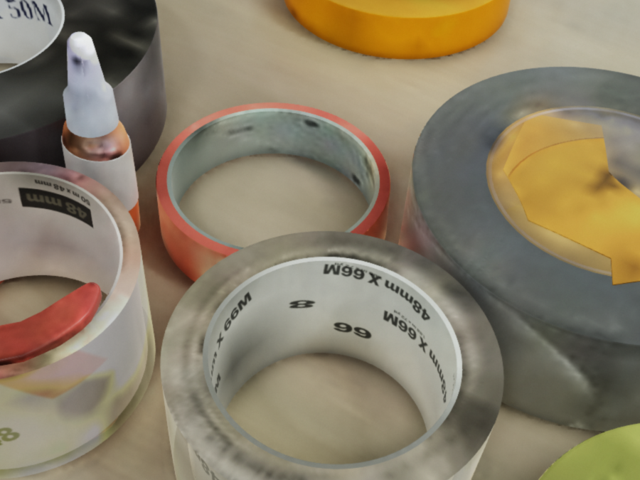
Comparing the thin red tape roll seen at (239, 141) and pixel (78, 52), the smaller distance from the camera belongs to pixel (78, 52).
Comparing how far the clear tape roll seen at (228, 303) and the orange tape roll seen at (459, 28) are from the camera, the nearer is the clear tape roll.
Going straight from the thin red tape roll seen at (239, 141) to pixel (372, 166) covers 6.1 centimeters.
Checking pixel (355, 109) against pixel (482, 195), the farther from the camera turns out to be pixel (355, 109).
